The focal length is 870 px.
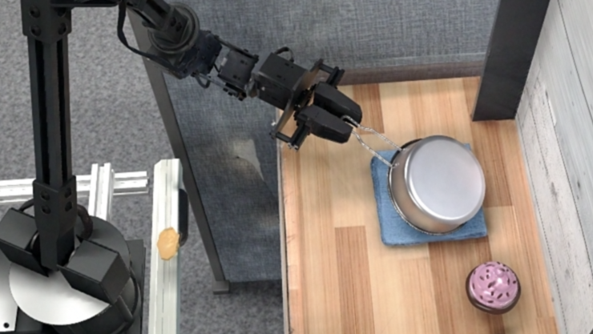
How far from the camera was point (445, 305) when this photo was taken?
82.6cm

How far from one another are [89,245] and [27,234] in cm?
5.5

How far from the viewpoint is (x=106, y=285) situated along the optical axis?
2.359 feet

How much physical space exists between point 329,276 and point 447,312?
11.8 centimetres

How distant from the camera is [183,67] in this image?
0.796 meters

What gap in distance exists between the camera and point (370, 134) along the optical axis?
931mm

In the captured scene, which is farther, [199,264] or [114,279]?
[199,264]

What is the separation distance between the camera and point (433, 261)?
0.850 metres

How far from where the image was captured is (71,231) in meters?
0.729

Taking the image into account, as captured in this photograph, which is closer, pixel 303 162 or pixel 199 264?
pixel 303 162

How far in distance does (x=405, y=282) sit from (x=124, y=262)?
0.878ft

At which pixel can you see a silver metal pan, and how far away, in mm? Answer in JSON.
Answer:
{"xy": [446, 199], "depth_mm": 827}

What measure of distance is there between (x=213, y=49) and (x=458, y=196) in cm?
27.6

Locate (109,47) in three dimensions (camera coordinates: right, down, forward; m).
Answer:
(-0.380, -0.242, 1.786)

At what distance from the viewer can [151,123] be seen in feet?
5.524

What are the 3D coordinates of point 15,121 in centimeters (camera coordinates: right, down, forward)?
(-54.3, -8.8, 170.3)

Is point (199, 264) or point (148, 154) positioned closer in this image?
point (199, 264)

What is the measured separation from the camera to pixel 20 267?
769 millimetres
